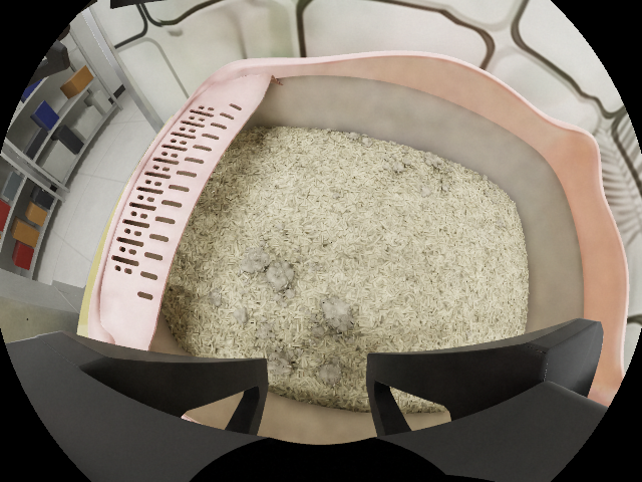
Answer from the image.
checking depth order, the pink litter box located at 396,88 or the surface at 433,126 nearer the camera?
The pink litter box located at 396,88

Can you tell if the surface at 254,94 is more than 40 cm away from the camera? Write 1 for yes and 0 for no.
0

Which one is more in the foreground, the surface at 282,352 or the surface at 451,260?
The surface at 282,352

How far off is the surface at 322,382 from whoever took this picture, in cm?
17.2 cm

